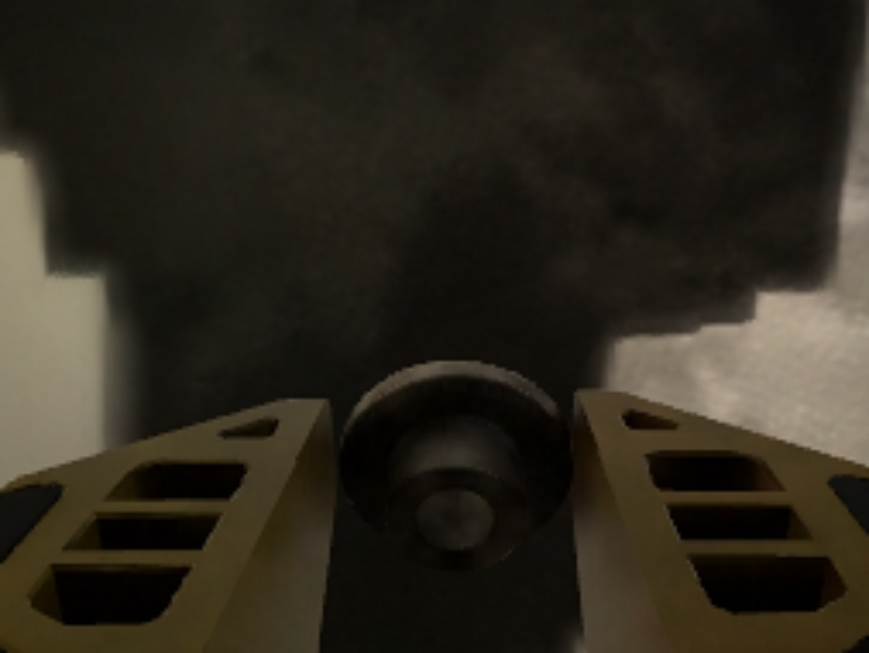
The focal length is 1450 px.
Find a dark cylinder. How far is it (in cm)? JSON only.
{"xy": [472, 462], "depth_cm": 15.0}
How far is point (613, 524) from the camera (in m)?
0.13
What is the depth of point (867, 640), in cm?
10.0
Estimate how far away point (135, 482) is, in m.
0.14
